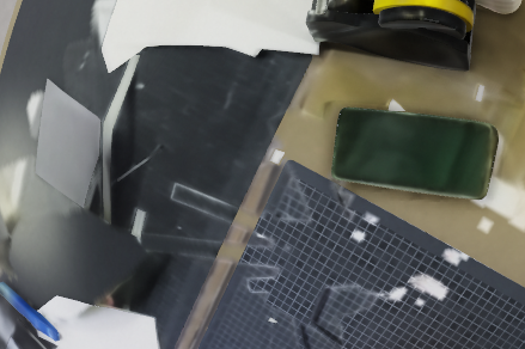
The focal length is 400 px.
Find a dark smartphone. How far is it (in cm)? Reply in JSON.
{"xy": [404, 154], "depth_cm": 37.7}
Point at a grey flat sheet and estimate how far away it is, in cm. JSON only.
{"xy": [71, 166], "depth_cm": 55.8}
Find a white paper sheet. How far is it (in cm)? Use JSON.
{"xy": [110, 335], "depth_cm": 58.0}
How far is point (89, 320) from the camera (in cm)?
59.6
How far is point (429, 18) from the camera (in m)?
0.28
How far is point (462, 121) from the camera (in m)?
0.35
